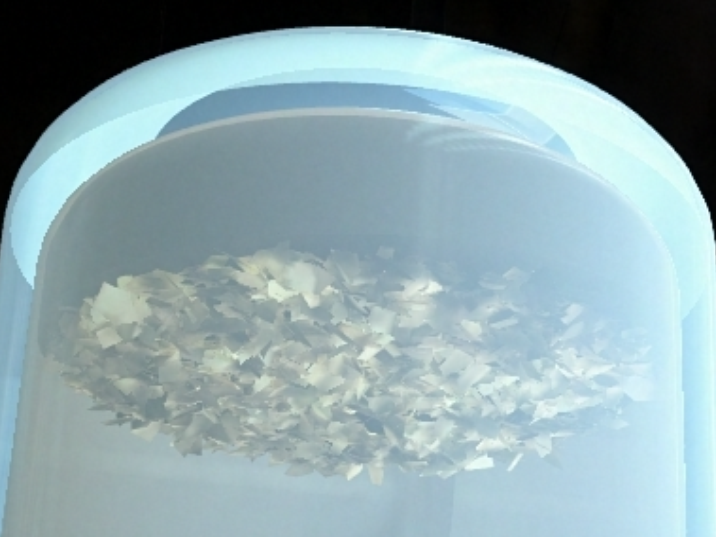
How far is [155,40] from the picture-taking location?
4.437 feet

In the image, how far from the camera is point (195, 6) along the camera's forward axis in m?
1.00

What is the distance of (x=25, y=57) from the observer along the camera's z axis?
4.494ft

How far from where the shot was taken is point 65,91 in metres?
1.39

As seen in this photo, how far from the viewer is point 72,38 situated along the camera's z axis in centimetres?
135.4
